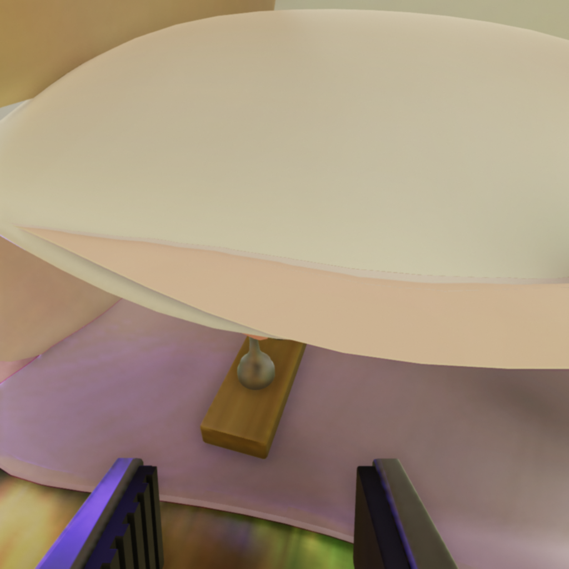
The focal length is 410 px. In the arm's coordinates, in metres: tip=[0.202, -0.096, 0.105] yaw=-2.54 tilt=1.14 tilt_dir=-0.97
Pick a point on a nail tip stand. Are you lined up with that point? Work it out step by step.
Nail tip stand: pixel (258, 365)
Where the gripper would land if lowered vertically: below the image
Offset right in the image ≈ -0.002 m
Offset up in the image ≈ 0.041 m
Image right, in the arm's axes = (cos(yaw), sin(yaw)) = (cos(-2.54), sin(-2.54)) = (-0.824, -0.566)
Image up, in the arm's axes = (-sin(yaw), cos(yaw)) = (0.566, -0.824)
Move = offset right · image right + offset up · image up = -0.002 · (-0.824, -0.566) + 0.041 · (0.566, -0.824) = (0.025, -0.033) m
New position = tip + move = (0.202, -0.096) + (0.025, -0.033) = (0.227, -0.129) m
Distance to move = √(0.025² + (-0.033)²) = 0.041 m
Lined up (within 0.02 m)? 0.041 ≥ 0.02, so no
